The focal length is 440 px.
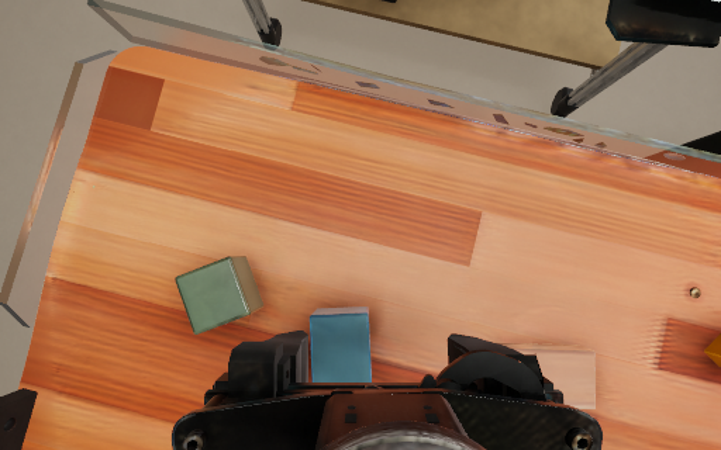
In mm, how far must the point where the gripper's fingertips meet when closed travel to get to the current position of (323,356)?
48

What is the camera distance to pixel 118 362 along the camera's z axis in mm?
241

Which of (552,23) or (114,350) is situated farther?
(552,23)

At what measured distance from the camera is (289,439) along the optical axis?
0.106m

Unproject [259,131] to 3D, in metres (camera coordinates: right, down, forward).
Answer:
(-0.056, -0.052, 0.249)

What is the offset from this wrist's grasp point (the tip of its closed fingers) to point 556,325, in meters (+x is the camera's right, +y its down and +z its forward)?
(0.099, 0.001, 0.068)

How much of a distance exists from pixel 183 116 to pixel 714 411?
1.079 feet

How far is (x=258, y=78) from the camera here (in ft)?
0.823

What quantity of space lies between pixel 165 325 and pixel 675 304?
27.6cm

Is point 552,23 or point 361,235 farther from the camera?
point 552,23

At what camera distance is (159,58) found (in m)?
0.252

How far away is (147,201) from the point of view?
247 mm

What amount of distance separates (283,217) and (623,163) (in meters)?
0.189

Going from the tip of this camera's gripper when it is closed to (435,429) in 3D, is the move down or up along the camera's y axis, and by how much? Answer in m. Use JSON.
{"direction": "up", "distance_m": 0.024}

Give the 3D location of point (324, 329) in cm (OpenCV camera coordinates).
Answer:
(-1.7, 5.0, 21.3)

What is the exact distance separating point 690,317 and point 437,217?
0.478 feet

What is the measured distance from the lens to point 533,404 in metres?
0.106

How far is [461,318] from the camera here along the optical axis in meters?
0.241

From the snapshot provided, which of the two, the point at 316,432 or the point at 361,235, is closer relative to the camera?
the point at 316,432

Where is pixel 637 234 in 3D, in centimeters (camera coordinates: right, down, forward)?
(15.1, 0.5, 24.2)

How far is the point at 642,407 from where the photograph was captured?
236 millimetres

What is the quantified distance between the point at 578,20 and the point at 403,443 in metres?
0.718

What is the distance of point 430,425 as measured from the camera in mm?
65

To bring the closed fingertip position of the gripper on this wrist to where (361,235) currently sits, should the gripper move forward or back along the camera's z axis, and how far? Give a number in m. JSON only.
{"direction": "forward", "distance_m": 0.073}

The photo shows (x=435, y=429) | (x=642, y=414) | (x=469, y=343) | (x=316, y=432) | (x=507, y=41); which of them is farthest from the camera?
(x=507, y=41)

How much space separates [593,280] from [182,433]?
0.217m

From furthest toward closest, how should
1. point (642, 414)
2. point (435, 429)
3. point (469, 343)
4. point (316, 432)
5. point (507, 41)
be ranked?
point (507, 41), point (642, 414), point (469, 343), point (316, 432), point (435, 429)
